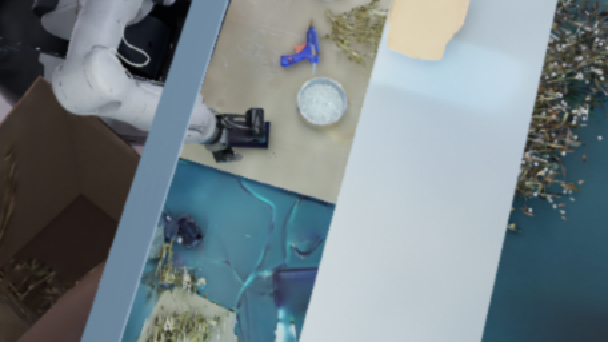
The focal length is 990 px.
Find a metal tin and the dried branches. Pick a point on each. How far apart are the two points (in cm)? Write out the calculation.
Metal tin: pixel (344, 103), depth: about 246.6 cm
Dried branches: pixel (174, 327), depth: about 232.7 cm
Gap across the image: about 67.9 cm
Depth gap = 246.6 - 232.7 = 13.9 cm
Straight-line distance = sqrt(gap across the image^2 + depth gap^2) = sqrt(67.9^2 + 13.9^2) = 69.3 cm
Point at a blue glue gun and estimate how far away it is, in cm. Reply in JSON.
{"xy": [308, 54], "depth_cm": 253.6}
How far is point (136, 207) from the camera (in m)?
1.38
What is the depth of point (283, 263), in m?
2.43
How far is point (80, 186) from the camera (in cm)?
315.3
